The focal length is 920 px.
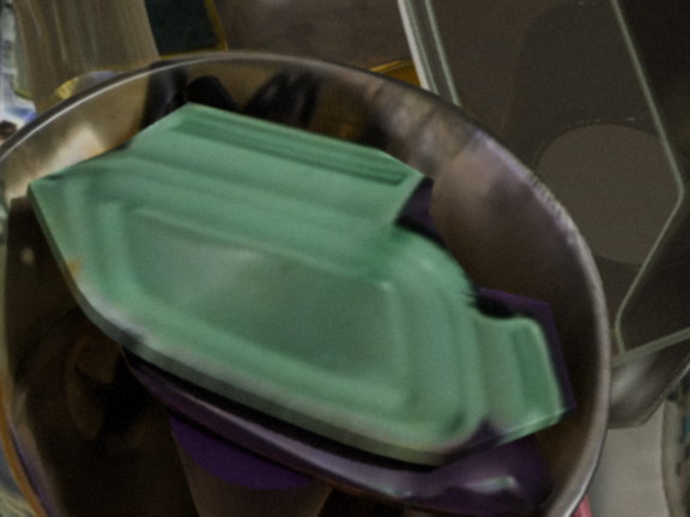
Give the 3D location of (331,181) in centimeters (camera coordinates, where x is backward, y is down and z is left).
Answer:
(-34.3, -2.9, 0.5)

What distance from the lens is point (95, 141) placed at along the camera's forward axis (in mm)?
364

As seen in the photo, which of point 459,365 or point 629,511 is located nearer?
point 459,365

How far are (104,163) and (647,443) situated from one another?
0.254m

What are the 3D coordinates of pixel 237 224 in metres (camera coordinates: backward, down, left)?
(-0.328, -0.012, 0.038)

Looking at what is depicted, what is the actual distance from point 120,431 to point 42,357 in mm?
49

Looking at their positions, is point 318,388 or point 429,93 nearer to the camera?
point 318,388

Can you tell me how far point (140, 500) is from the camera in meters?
0.365

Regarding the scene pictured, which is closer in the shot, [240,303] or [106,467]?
[240,303]

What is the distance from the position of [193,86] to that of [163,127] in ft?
0.076

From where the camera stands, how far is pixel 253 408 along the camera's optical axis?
0.978ft

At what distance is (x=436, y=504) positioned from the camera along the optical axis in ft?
0.930

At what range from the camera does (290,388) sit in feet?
0.953

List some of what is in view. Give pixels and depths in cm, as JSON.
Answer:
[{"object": "mint green container", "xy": [447, 363], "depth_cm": 30.2}]

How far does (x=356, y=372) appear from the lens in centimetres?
29.7

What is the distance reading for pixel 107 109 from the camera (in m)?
0.362

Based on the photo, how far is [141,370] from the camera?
0.299 meters
